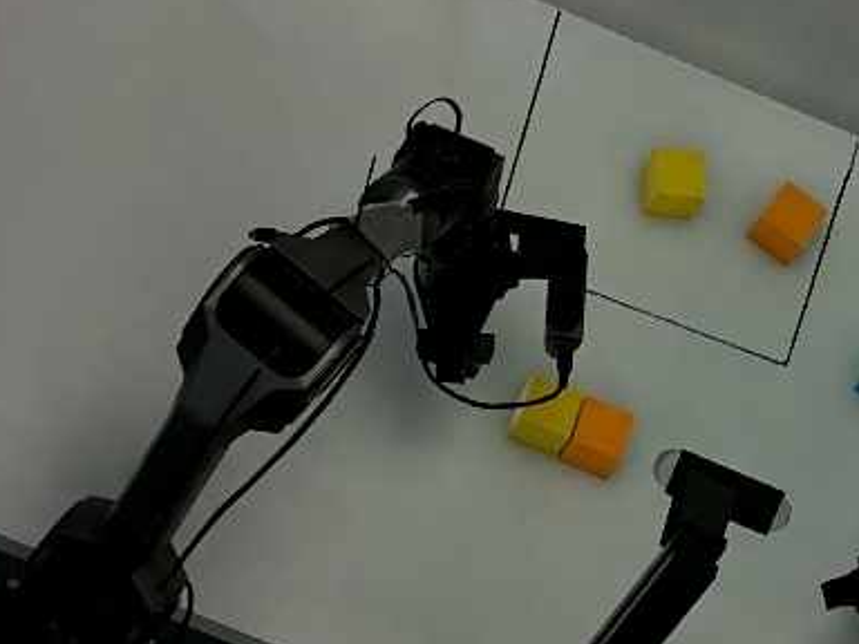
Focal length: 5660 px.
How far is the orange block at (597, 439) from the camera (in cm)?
432.4
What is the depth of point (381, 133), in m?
4.307
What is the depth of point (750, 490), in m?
3.539
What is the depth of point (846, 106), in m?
4.412
